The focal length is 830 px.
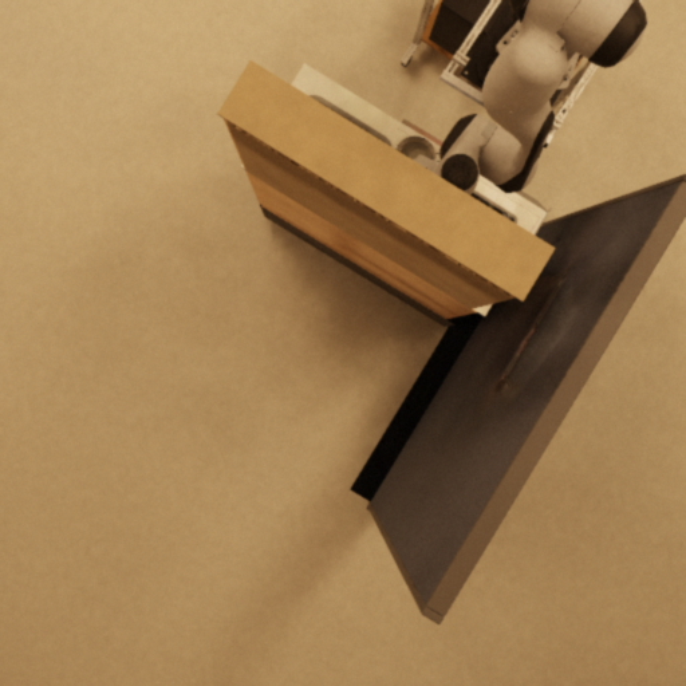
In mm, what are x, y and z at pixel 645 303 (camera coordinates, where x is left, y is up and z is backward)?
(-953, 125, -2609)

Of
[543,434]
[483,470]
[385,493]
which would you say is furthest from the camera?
[385,493]

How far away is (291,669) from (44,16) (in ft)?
7.105

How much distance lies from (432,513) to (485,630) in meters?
0.849

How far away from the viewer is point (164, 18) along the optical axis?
257.2 centimetres

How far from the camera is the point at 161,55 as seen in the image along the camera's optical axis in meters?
2.572

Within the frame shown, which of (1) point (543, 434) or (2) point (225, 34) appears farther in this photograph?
(2) point (225, 34)

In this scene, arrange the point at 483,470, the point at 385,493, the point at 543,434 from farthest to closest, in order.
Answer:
1. the point at 385,493
2. the point at 483,470
3. the point at 543,434

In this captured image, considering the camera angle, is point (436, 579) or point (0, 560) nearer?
point (436, 579)

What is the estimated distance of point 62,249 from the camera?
2561 millimetres

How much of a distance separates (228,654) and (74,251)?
134.0 centimetres

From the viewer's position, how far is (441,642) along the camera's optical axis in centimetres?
258.6

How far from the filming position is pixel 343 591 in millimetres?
2579

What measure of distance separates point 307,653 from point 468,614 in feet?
1.694

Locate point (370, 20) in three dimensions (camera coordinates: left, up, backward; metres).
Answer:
(-0.086, 1.009, -2.590)

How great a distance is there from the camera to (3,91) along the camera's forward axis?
255.8cm

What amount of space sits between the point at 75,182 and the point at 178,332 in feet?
1.849

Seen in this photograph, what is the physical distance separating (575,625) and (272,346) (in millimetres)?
1292

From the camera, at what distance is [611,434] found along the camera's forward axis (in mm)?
2604

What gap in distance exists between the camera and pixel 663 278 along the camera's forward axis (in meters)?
2.611

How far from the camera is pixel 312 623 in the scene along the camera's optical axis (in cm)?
257.6

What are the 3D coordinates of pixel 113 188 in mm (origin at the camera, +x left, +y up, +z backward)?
(713, 480, -2566)
